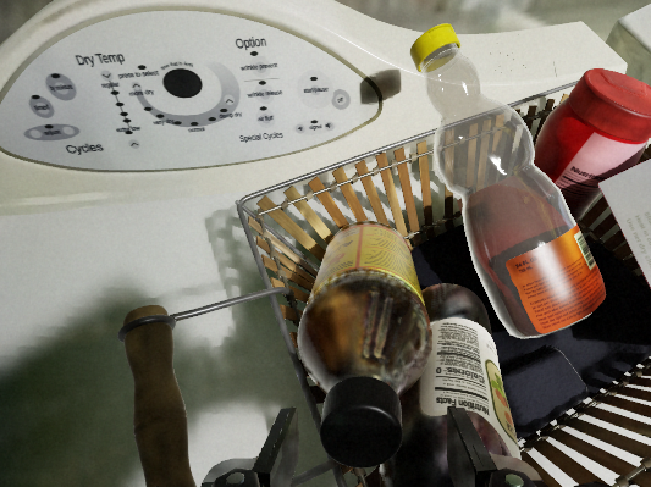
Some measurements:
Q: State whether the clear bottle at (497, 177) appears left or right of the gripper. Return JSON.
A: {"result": "right"}
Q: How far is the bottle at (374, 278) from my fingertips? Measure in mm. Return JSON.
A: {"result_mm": 66}
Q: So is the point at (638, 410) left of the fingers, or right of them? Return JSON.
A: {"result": "right"}
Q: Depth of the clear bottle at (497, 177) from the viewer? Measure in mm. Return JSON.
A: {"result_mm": 257}
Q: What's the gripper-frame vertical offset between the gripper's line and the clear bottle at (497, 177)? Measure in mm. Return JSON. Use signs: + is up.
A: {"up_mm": 108}
